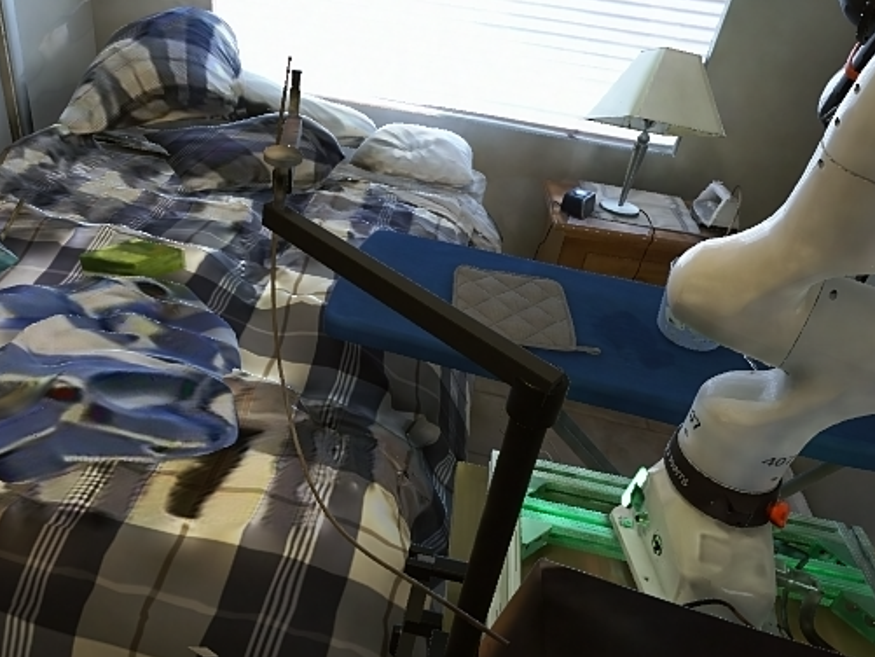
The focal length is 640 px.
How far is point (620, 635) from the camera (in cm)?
53.4
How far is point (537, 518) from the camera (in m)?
0.82
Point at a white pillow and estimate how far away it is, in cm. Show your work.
Pixel: (395, 159)
Edge pixels: (363, 142), (471, 165)
Apparent span = sqrt((471 - 363)^2 + (165 - 142)^2) = 110 px
True span: about 36.3 cm
Distance = focal length * true span / apparent span = 640 * 36.3 / 110 = 211.2 cm
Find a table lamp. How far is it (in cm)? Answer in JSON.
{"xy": [676, 89], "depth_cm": 186.2}
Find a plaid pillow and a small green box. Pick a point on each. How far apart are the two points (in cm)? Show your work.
Plaid pillow: at (145, 58), depth: about 209.6 cm
Small green box: at (121, 254), depth: about 132.4 cm
Gap across the image: about 68.9 cm
Depth gap = 209.6 - 132.4 = 77.2 cm
Total distance = sqrt(gap across the image^2 + depth gap^2) = sqrt(68.9^2 + 77.2^2) = 103.5 cm
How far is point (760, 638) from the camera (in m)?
0.55
